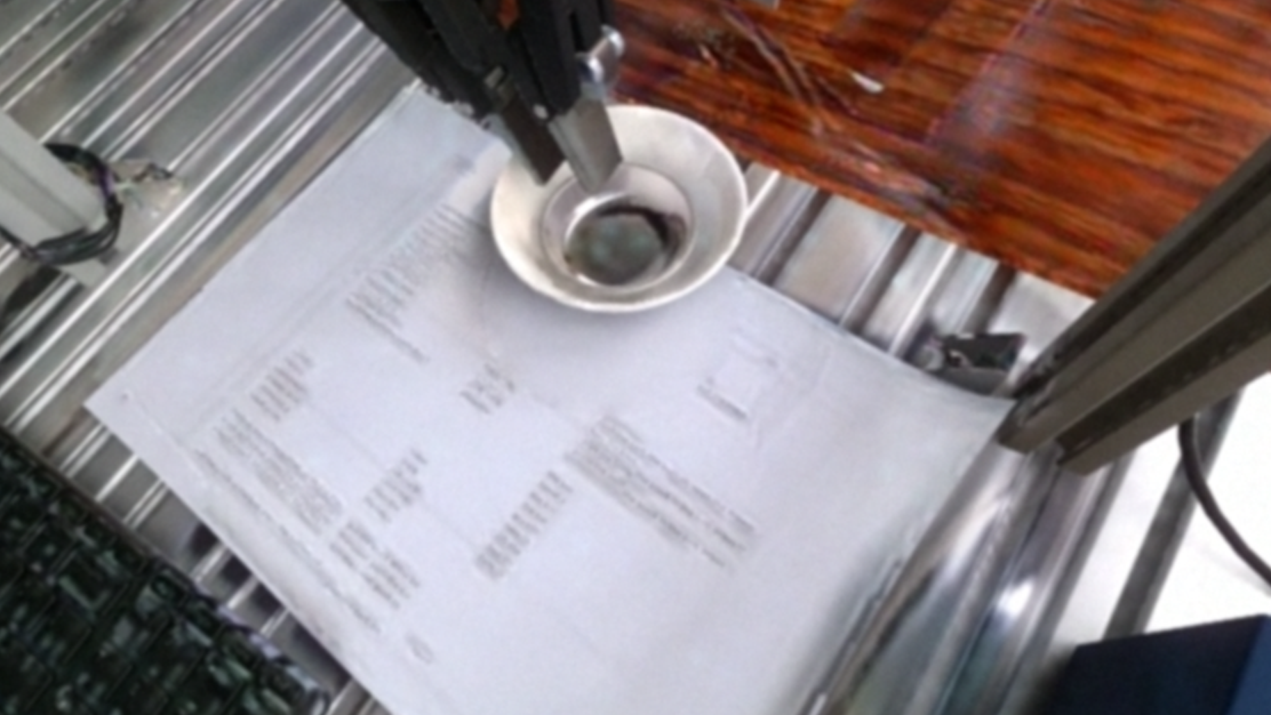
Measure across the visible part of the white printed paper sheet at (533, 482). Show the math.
Physical size ≈ 30.2 cm
Edges: (213, 280), (840, 675)
Size in the image = sqrt((840 - 213)^2 + (675 - 280)^2) = 741 px
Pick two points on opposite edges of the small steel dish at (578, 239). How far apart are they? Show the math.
Physical size ≈ 6.4 cm
Edges: (542, 250), (694, 207)
Size in the image = sqrt((694 - 542)^2 + (250 - 207)^2) = 158 px
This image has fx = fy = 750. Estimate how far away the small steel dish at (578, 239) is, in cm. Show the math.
Distance from the camera = focal length * physical size / size in the image = 750 * 6.4 / 158 = 30.4 cm
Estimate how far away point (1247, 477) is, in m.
0.26
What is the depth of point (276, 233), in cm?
35.1
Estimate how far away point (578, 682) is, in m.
0.26
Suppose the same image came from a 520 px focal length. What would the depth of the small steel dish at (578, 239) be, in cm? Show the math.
Distance from the camera = focal length * physical size / size in the image = 520 * 6.4 / 158 = 21.1 cm
